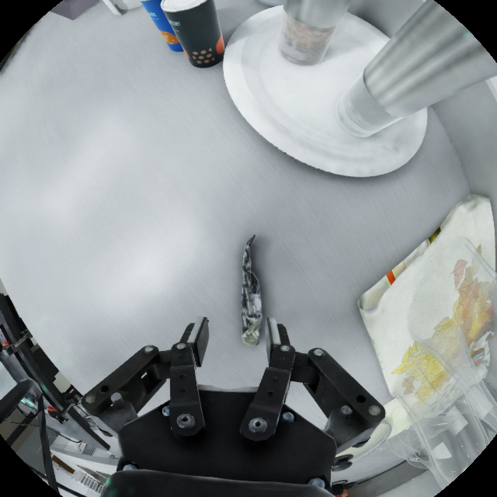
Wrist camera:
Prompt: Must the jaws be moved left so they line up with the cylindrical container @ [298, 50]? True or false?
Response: False

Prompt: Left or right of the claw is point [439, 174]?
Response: Right

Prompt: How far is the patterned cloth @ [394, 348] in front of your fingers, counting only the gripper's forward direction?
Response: About 4.3 cm

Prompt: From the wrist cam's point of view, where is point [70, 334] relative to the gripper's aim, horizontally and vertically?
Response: Left 27.7 cm, down 9.3 cm

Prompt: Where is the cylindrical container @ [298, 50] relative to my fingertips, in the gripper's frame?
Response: Right 5.5 cm, up 24.1 cm, forward 2.2 cm

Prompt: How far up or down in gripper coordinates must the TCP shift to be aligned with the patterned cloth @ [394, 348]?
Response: Down 8.4 cm

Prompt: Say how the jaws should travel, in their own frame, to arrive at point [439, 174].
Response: Right 24.2 cm, up 14.4 cm, forward 4.6 cm

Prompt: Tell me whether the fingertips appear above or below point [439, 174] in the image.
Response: Below

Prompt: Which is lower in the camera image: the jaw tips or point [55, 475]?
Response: Point [55, 475]

